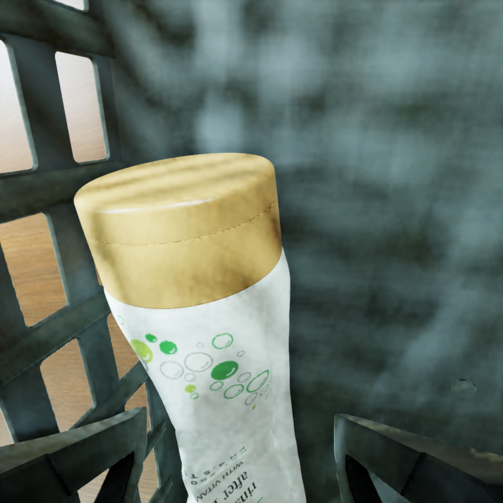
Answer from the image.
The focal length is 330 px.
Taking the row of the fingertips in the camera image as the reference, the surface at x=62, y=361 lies above it.
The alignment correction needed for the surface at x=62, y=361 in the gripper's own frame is 11.9 cm left and 1.3 cm down.
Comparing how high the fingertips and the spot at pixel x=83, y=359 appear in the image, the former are lower.
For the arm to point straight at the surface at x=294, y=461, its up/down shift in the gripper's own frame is 2.4 cm down.
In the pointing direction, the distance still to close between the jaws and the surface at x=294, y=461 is 2.0 cm.
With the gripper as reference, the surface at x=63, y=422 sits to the left.
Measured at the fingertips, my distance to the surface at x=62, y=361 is 15.5 cm.
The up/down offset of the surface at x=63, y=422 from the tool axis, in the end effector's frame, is 6.8 cm down.
